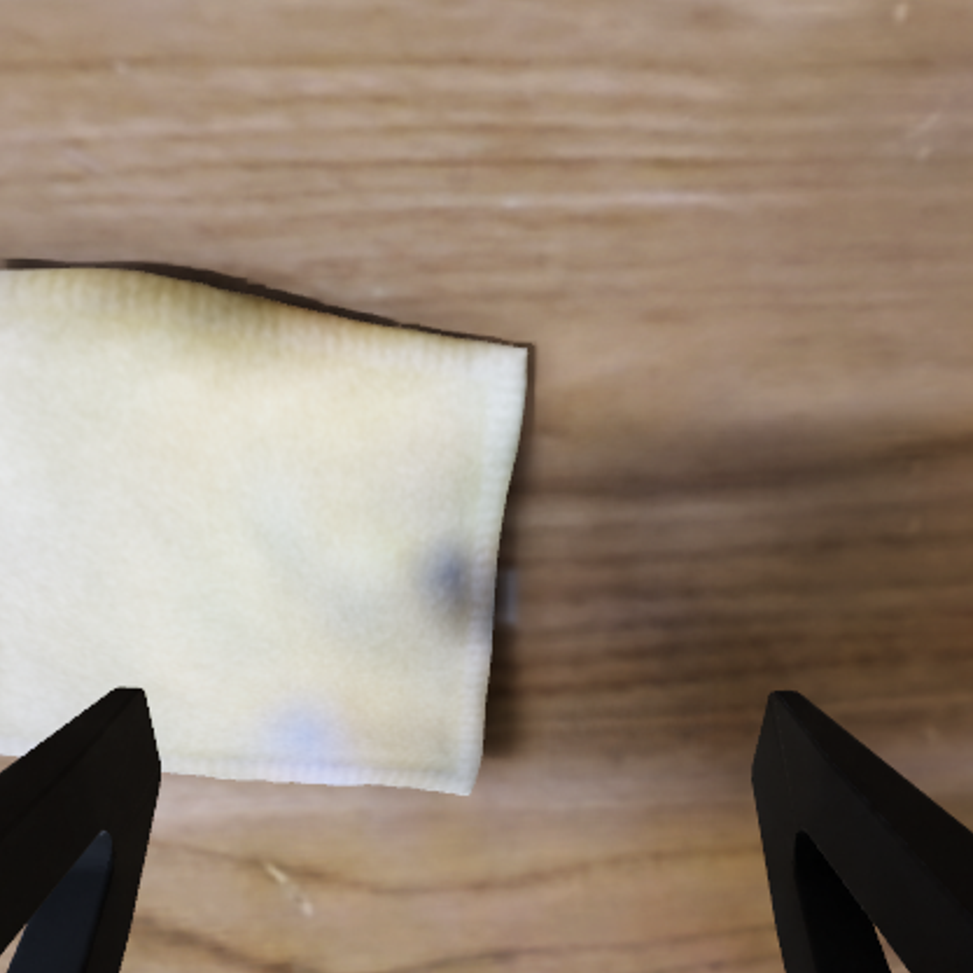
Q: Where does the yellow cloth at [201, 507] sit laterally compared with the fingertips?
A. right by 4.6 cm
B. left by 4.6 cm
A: B. left by 4.6 cm
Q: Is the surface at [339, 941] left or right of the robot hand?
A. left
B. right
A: A. left
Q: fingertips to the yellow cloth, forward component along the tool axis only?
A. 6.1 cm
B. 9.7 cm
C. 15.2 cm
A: A. 6.1 cm
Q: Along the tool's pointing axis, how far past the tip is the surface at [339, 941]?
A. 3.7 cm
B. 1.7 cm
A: A. 3.7 cm
